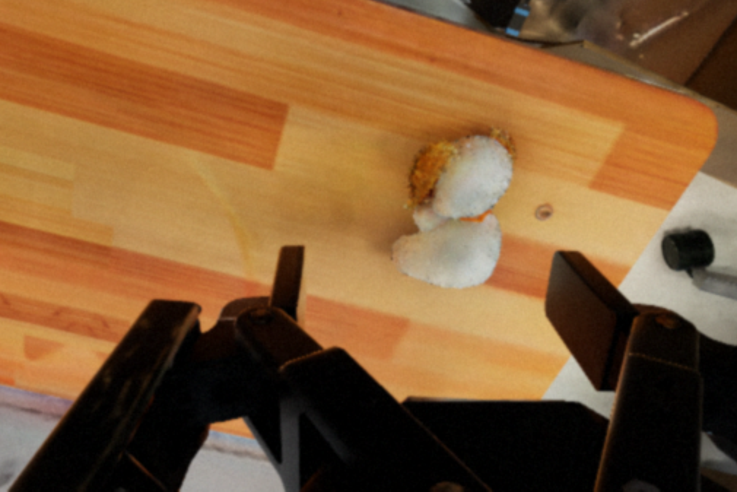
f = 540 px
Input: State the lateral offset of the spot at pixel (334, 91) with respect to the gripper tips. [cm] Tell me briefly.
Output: Best guess: 2.8 centimeters left.
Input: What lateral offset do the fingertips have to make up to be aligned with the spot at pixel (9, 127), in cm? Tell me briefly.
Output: Roughly 16.3 centimeters left for the spot at pixel (9, 127).
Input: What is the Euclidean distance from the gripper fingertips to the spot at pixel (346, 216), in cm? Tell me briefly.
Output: About 7.9 centimeters.
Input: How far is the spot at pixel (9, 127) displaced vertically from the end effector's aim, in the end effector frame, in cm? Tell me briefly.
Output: Go 2.7 centimeters up.
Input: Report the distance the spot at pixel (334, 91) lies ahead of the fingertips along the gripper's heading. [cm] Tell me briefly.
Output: 6.6 centimeters.
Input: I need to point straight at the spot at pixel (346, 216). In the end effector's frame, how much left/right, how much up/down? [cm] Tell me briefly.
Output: It's 2.2 centimeters left and 1.3 centimeters down.
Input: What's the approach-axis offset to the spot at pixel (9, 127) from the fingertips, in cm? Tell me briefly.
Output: 7.0 centimeters in the pointing direction.
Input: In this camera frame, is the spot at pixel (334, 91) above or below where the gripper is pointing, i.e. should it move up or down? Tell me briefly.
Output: It's up.
